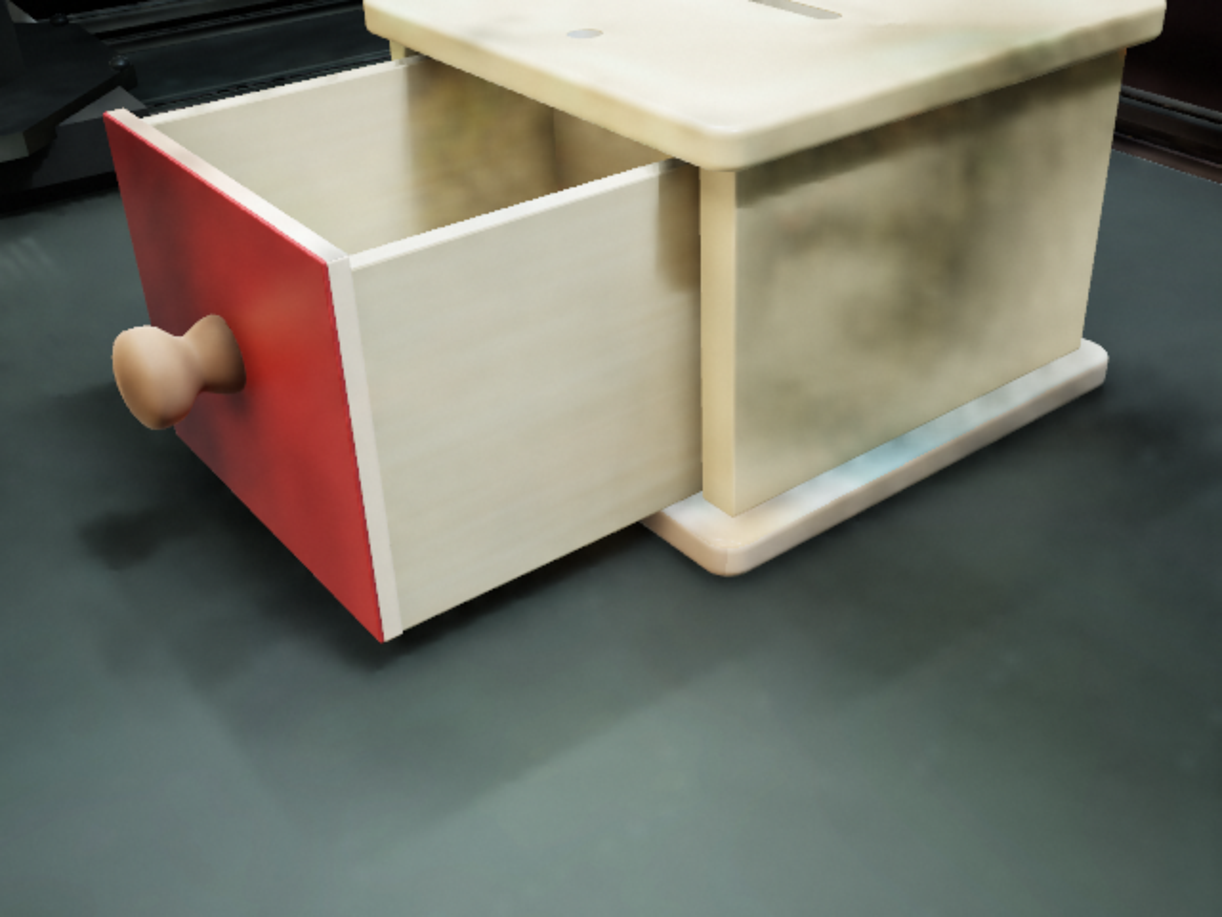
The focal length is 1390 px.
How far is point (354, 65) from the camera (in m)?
0.630
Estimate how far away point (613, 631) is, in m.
0.314
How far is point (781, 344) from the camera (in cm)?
31.6
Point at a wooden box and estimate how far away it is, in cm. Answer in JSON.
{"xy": [768, 184], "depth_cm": 29.2}
